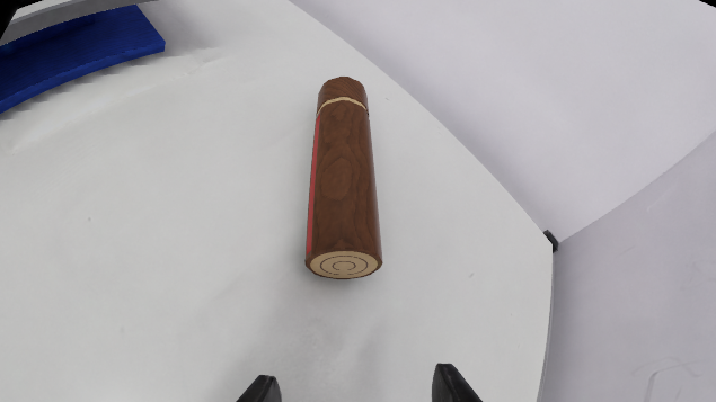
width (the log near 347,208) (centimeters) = 4
